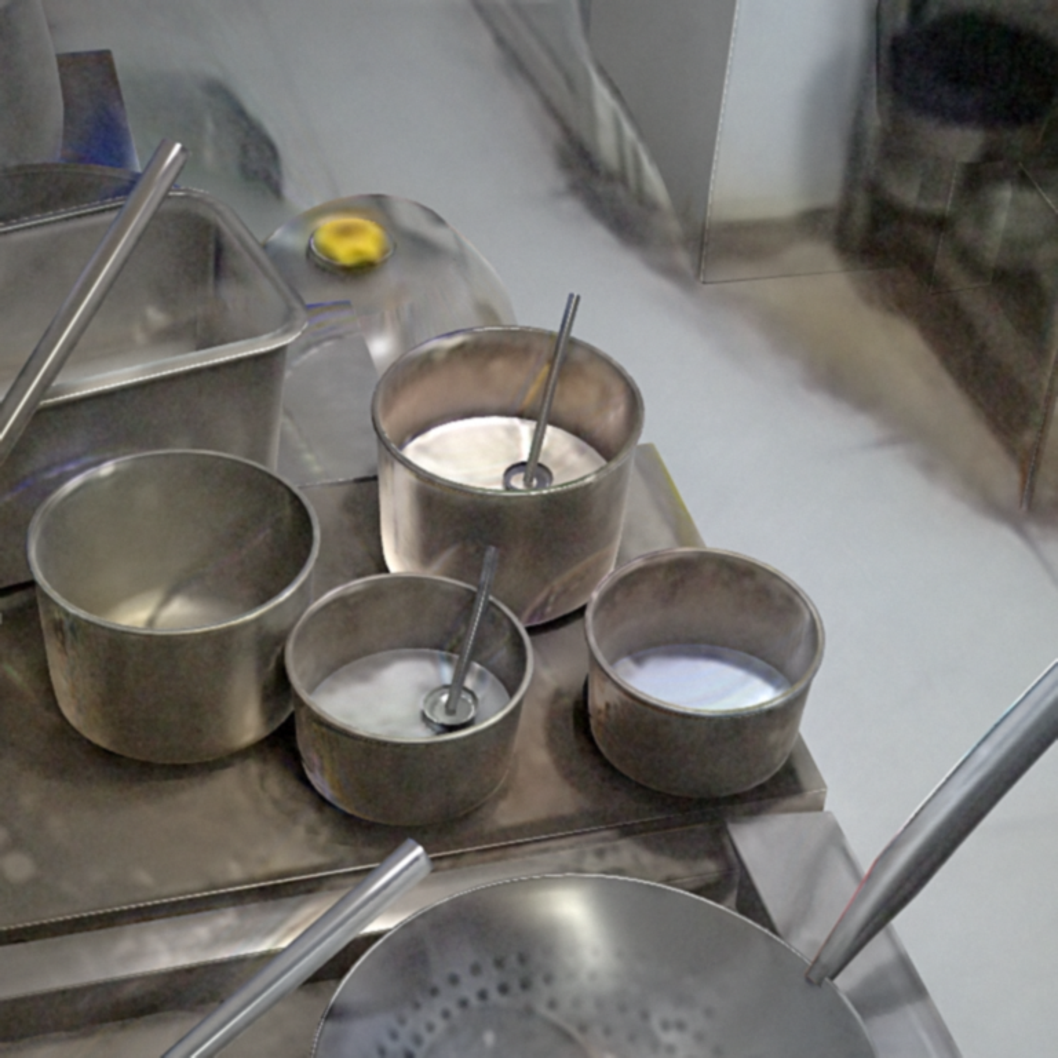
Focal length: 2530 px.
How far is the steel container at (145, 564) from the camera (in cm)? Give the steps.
Real span ~ 18.4 cm
Edge pixels: (172, 449), (172, 762)
Span in pixels = 762 - 449 = 313 px
Depth = focal length * real span / span in pixels = 2530 * 18.4 / 313 = 148.7 cm
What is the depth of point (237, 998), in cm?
123.0
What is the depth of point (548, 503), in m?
1.442
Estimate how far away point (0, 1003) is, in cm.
130.0
